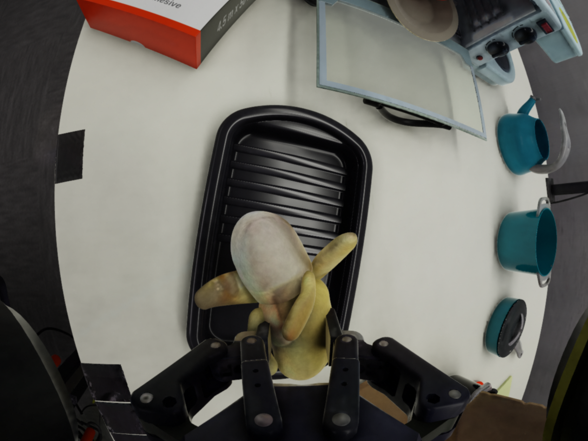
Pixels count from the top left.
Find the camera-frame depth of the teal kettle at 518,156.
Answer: 13.7 inches
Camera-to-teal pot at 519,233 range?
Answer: 12.6 inches
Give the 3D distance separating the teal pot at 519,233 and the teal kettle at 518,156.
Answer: 5.5 inches
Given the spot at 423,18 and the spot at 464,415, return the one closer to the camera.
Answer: the spot at 464,415
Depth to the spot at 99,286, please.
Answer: 8.2 inches
